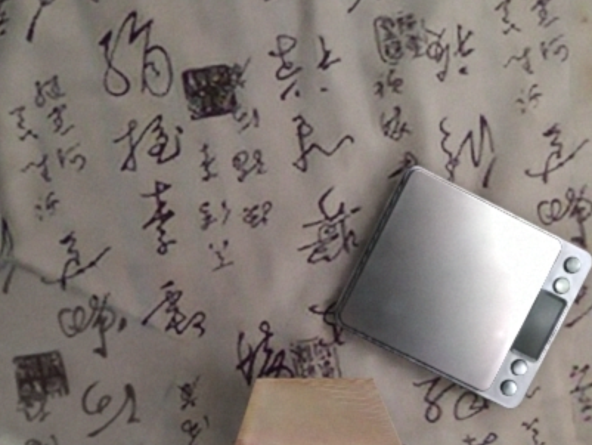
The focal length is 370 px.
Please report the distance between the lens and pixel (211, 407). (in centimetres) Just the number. 23.5
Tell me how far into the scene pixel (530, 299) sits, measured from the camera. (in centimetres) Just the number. 21.2
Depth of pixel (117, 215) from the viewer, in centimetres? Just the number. 23.7
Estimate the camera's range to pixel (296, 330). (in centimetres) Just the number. 23.0
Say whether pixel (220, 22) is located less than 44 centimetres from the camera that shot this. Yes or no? Yes.
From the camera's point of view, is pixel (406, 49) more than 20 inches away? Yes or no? No.
